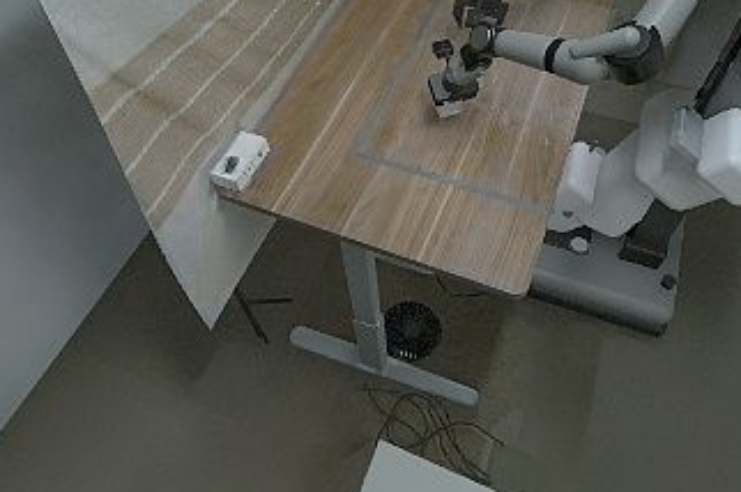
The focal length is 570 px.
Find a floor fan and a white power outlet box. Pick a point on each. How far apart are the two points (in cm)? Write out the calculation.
Floor fan: pixel (419, 325), depth ≈ 192.8 cm
White power outlet box: pixel (235, 155), depth ≈ 132.0 cm
Difference across the image ≈ 71.7 cm
Depth difference = 192.8 − 132.0 = 60.8 cm
Distance = √(difference across the image² + depth difference²) = √(71.7² + 60.8²) = 94.0 cm
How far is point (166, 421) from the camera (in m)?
1.886
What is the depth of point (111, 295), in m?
2.182
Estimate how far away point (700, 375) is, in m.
1.844
